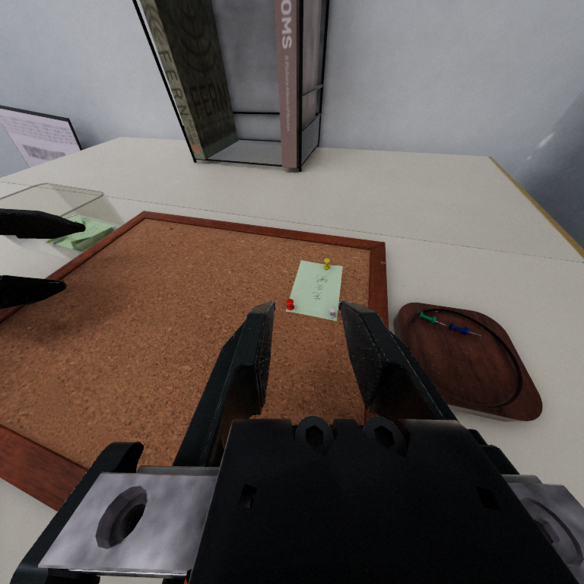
The gripper is lined up with pixel (284, 143) once it moves 0.028 meters left and 0.140 meters up.
From the hand's current position, the green note is to the right.
The axial distance from the jaws to the green note is 0.085 meters.
The lateral move that lines the hand up with pixel (206, 244) is 0.131 meters left.
To line the gripper up with pixel (140, 376), it needs to move 0.135 meters left.
